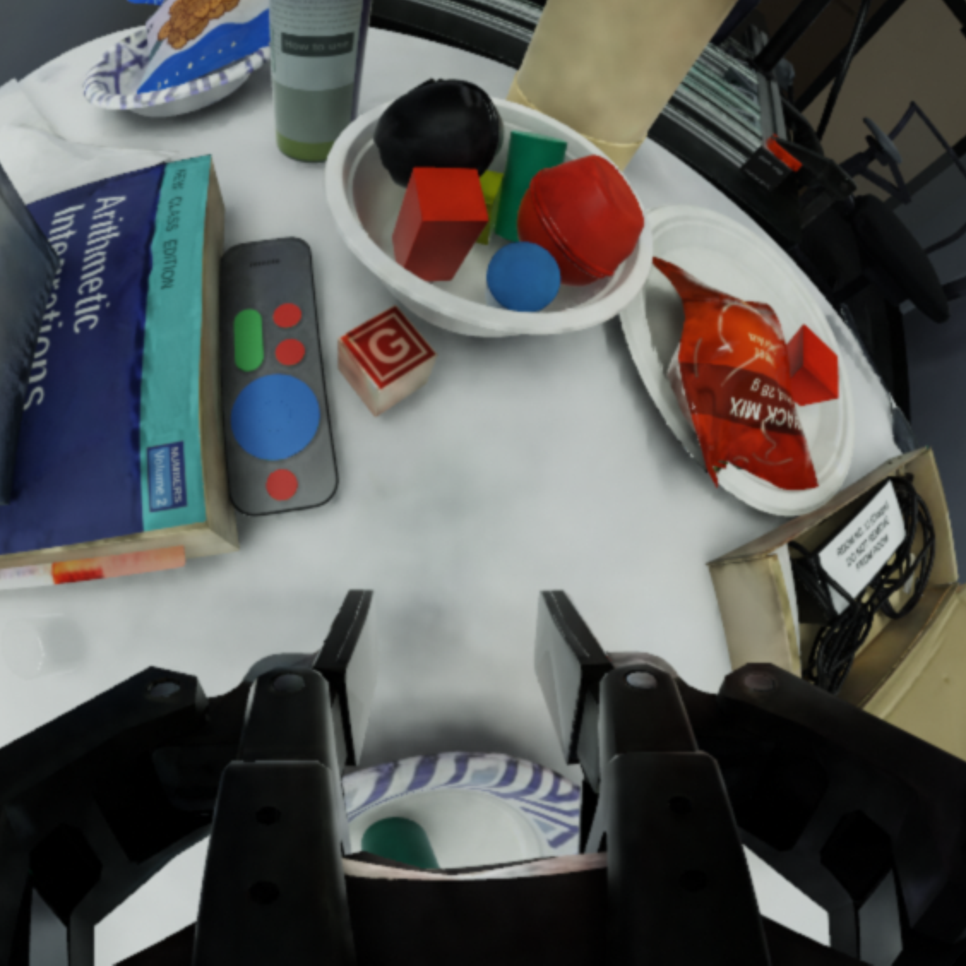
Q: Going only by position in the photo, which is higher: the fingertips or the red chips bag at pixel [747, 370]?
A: the red chips bag at pixel [747, 370]
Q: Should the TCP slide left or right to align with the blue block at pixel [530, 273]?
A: right
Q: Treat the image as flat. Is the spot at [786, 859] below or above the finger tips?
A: below
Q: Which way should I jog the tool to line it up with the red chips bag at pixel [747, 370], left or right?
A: right
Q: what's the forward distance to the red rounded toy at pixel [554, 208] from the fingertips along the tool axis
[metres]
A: 0.094
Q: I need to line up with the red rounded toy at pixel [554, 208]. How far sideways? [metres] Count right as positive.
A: 0.043
